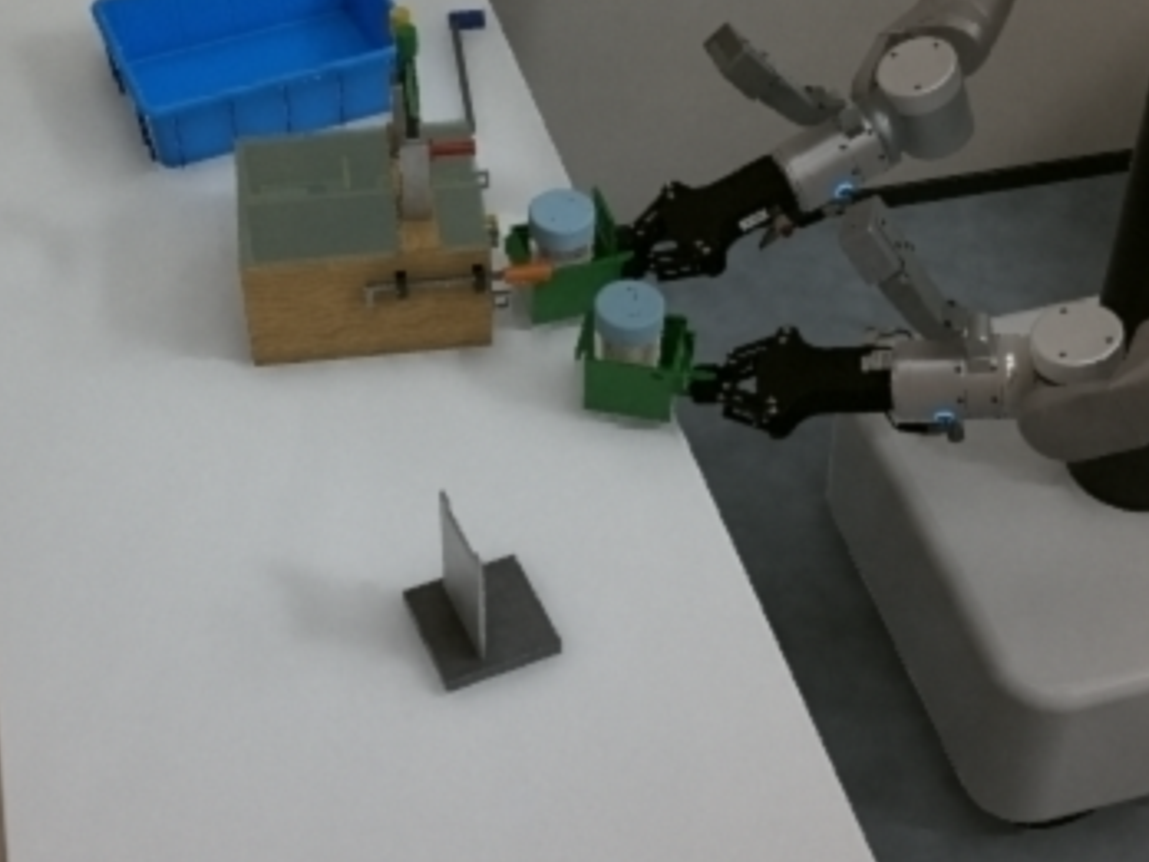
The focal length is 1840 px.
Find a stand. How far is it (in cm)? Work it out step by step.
Position in the image: (503, 606)
Edge pixels: (410, 617), (517, 563)
Apparent span = √((517 - 410)² + (617 - 563)²) = 120 px
Physical span ≈ 8.2 cm
Depth = focal length · physical span / apparent span = 1840 · 8.2 / 120 = 125.7 cm
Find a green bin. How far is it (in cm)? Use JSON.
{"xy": [609, 384], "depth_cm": 130.4}
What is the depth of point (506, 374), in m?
1.368
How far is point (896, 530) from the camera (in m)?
1.800
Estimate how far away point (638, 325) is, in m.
1.269
